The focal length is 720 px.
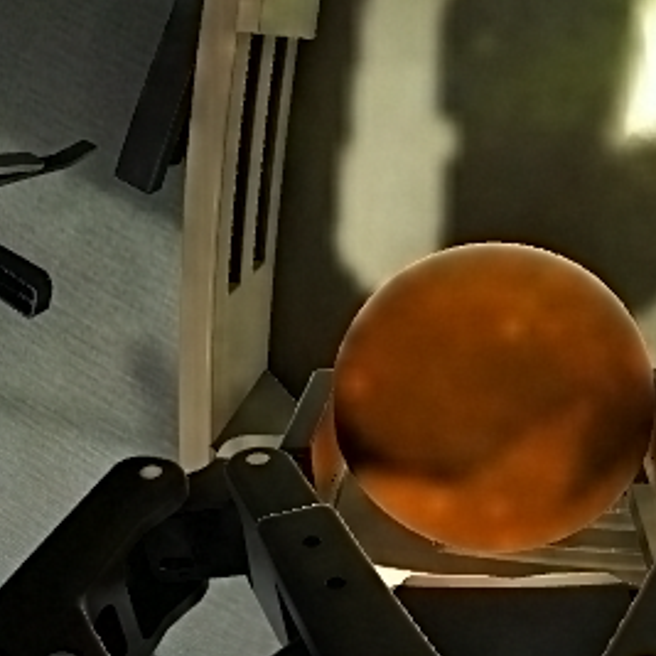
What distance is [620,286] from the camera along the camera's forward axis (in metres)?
0.19

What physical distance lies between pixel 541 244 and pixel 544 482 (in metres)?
0.09

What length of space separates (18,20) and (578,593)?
1129mm

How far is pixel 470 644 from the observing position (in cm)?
8.2

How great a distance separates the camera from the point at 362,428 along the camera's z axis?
136 millimetres

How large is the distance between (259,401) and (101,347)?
986 millimetres

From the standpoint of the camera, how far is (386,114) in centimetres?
18.4

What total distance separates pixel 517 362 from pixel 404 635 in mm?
60

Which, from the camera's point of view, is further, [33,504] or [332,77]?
[33,504]

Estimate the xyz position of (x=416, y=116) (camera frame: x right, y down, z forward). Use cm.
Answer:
(2.3, -5.5, 18.3)

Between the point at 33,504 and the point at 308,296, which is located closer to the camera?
the point at 308,296

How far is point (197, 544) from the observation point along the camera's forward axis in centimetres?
11.9

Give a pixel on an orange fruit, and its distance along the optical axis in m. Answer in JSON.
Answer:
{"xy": [517, 369], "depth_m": 0.122}

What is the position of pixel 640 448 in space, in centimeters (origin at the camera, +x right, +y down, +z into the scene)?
(6.0, 2.6, 13.3)

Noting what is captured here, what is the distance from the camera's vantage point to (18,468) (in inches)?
50.51

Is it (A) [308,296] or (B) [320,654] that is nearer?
(B) [320,654]

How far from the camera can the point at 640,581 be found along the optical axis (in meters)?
0.17

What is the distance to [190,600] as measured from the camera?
0.12m
